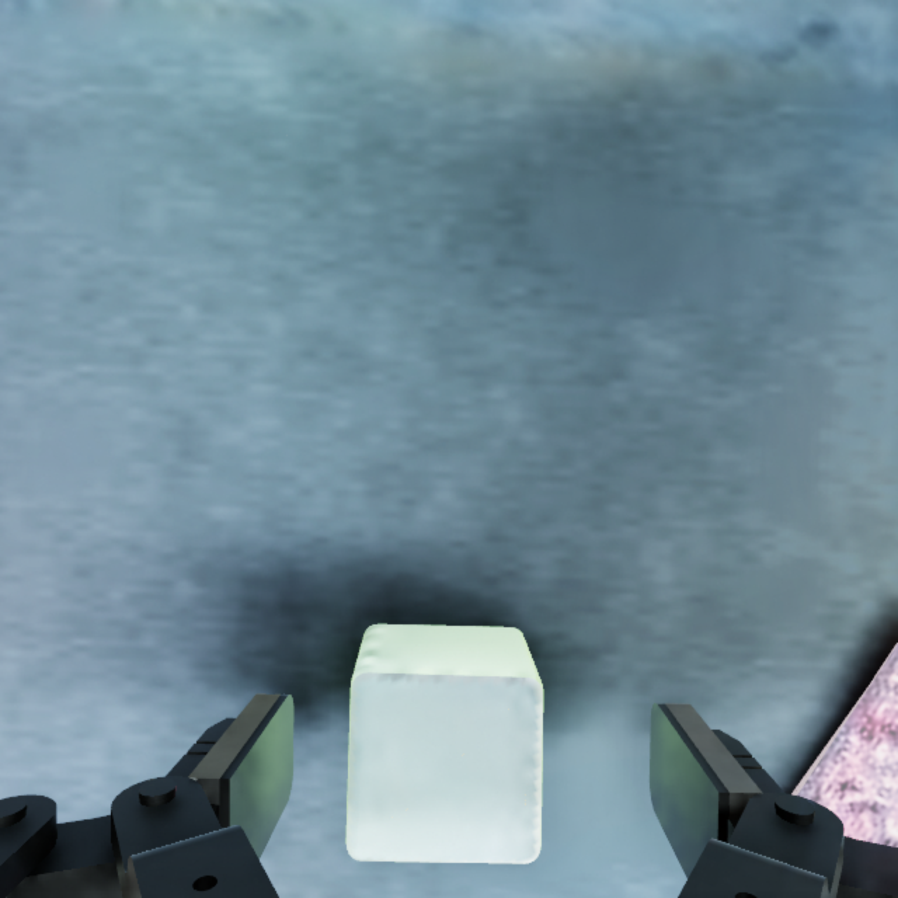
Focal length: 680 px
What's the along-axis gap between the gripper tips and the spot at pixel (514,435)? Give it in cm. Approx. 1.8 centimeters.
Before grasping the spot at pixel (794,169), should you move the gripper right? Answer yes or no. yes
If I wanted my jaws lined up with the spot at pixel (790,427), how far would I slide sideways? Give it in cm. Roughly 7.4 centimeters to the right for the spot at pixel (790,427).
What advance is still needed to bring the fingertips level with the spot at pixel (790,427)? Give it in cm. 2.0 centimeters along the approach axis.
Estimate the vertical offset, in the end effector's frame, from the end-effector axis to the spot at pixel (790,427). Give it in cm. Shift 6.5 centimeters up to line up.
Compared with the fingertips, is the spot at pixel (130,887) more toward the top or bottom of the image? The spot at pixel (130,887) is closer to the bottom edge than the fingertips.
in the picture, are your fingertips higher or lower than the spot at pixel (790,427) The fingertips are lower in the picture.
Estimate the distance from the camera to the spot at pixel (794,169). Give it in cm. The camera is 15.7 centimeters from the spot at pixel (794,169).
